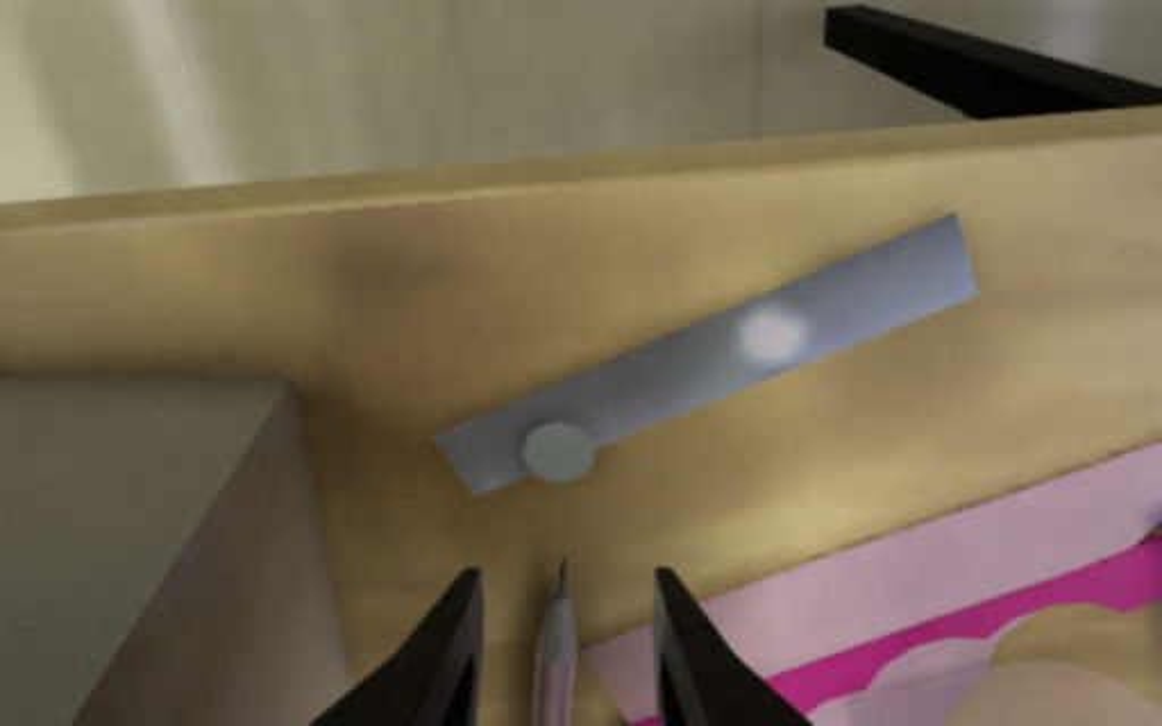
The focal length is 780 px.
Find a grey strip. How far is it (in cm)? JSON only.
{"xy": [613, 407], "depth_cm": 16.8}
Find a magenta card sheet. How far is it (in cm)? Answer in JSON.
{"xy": [1122, 579], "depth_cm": 19.3}
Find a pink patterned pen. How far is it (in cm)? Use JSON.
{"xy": [559, 640], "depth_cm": 19.3}
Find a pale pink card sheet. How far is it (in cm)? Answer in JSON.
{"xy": [834, 620], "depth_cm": 20.0}
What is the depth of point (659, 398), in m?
0.167
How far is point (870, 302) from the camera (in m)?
0.156
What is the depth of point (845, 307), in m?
0.157
